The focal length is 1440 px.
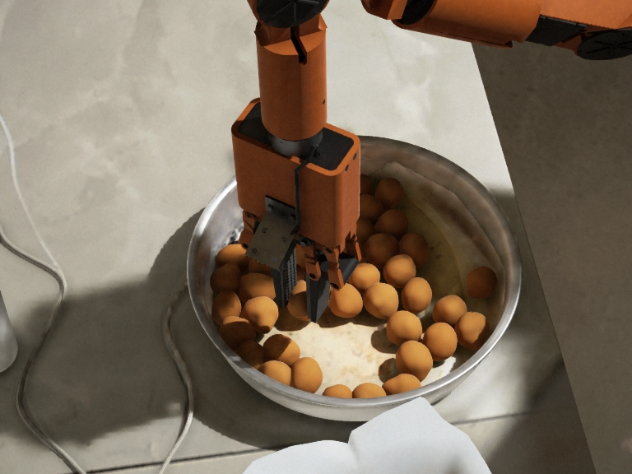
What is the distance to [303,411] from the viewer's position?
1131 mm

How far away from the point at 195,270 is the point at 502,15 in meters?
0.351

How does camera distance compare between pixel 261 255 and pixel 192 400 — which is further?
pixel 192 400

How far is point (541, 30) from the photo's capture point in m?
1.008

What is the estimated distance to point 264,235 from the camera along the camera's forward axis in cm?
101.0

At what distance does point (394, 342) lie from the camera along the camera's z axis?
117.3cm

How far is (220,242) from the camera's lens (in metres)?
1.231

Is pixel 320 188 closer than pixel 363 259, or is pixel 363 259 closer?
pixel 320 188

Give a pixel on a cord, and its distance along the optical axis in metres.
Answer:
(44, 264), 1.231 metres

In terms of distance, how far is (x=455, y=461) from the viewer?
3.499 feet

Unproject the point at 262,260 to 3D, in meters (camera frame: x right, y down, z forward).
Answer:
(-0.038, 0.016, 1.006)

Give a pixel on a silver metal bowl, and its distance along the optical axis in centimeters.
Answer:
(228, 212), 122.7 centimeters

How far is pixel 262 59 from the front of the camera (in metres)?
0.890

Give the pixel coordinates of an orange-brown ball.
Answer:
(224, 299)

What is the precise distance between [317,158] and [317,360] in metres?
0.266

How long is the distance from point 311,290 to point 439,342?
13.0 centimetres

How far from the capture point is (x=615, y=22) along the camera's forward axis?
3.369ft

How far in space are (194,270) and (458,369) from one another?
8.98 inches

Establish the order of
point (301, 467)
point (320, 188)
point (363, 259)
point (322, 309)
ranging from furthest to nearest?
point (363, 259) > point (322, 309) > point (301, 467) > point (320, 188)

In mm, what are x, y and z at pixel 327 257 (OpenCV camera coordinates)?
(8, 14, 1034)
